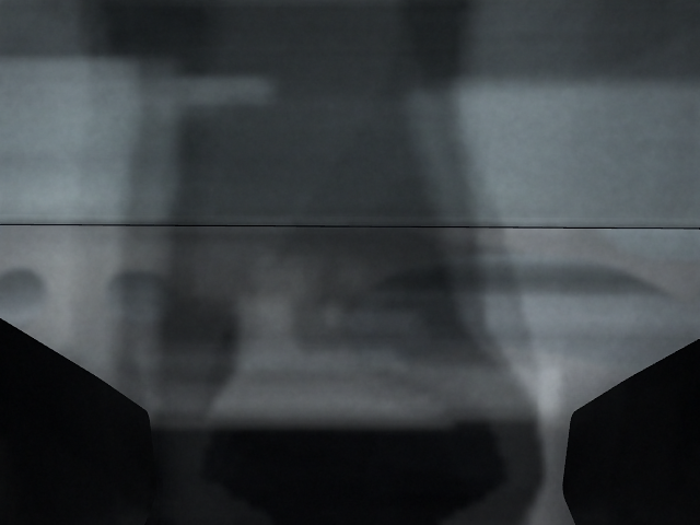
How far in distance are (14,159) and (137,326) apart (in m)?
0.028

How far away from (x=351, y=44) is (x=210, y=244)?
33 mm

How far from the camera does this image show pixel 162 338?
9.7 cm

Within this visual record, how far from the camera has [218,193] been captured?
0.097m

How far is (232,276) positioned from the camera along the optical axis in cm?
9.7

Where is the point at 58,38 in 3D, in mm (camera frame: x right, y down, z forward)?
(-39, -30, 97)

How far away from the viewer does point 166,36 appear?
9.7 cm

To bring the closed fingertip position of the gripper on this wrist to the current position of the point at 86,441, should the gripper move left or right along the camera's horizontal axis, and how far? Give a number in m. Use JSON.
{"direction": "left", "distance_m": 0.025}

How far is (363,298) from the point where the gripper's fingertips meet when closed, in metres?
0.020

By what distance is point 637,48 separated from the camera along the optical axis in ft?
0.320

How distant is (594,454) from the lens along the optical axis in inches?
3.07

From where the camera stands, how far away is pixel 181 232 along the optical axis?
0.097 m

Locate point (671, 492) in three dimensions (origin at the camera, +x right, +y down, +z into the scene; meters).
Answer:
(0.027, 0.019, 0.061)

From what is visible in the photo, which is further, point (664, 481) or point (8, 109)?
point (8, 109)

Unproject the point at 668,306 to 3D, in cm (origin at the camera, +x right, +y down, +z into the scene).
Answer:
(4.3, 0.6, 9.7)

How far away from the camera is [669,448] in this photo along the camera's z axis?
0.061 metres

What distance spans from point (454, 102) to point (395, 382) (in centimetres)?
3.9

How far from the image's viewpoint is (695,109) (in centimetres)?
9.9

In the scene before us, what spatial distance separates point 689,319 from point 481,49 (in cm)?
4.6

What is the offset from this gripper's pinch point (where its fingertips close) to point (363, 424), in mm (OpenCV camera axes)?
(1, -1, 10)

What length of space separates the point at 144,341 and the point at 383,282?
3.3 centimetres

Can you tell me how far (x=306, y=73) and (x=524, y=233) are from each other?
3.6 centimetres

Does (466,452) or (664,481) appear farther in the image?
(466,452)
